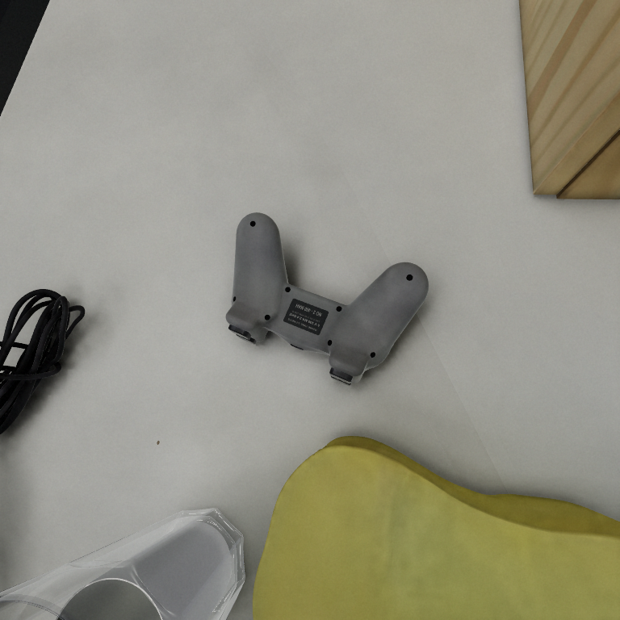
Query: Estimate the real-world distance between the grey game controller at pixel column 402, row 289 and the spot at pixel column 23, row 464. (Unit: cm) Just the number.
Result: 33.4
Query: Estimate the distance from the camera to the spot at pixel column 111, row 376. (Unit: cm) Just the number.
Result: 28.7
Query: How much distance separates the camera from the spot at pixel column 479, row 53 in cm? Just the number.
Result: 32.0
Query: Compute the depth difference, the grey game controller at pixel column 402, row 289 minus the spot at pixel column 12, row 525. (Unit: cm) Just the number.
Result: -4.2
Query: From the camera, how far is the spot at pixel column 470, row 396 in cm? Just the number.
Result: 24.5
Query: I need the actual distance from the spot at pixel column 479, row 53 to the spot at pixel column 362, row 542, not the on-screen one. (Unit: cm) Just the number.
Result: 41.4
